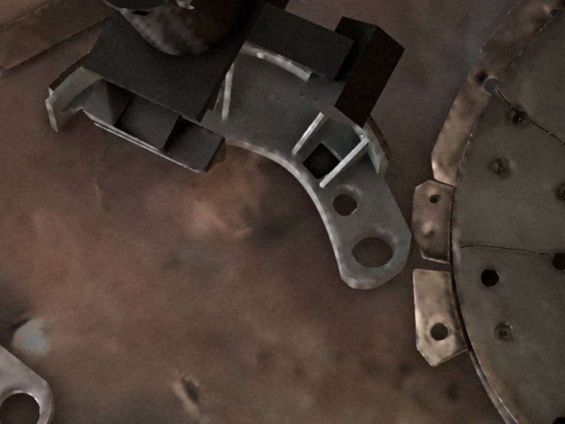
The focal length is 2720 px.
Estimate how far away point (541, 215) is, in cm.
138.0
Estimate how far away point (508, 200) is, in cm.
138.4
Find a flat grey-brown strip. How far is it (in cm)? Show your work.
Position in the image: (13, 53)
Endpoints: (40, 8), (59, 43)
Apparent size = sqrt((59 - 40)^2 + (43 - 8)^2) = 40 px
Real size ≈ 2.2 cm
Distance = focal length * real size / apparent size = 2720 * 2.2 / 40 = 149.6 cm
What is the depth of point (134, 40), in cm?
127.7
